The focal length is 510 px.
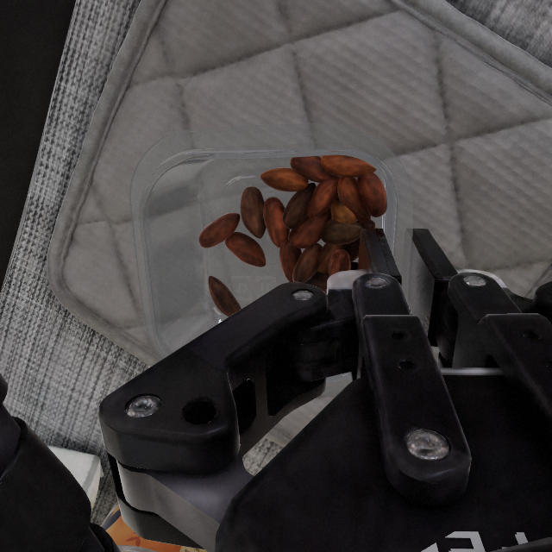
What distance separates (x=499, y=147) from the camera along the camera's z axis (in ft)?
0.652

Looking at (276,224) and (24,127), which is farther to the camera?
(24,127)

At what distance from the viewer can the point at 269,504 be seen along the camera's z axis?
0.228ft

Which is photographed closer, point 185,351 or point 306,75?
point 185,351

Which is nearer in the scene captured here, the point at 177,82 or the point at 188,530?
the point at 188,530

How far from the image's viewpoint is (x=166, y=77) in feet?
0.710

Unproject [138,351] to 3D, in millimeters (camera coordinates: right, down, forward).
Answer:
(-71, 39, 263)

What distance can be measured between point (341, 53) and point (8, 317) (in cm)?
22.4

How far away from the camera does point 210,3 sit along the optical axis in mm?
203

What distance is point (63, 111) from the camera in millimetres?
239

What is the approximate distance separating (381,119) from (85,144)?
0.133m

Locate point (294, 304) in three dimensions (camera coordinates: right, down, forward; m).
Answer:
(0.004, 0.007, 0.114)

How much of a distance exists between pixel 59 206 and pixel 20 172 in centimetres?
2.6

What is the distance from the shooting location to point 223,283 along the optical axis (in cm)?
19.8

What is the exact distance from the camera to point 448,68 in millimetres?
194

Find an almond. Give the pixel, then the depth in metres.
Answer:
[250,208], 0.181 metres

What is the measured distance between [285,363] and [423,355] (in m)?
0.043

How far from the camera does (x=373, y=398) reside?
0.085m
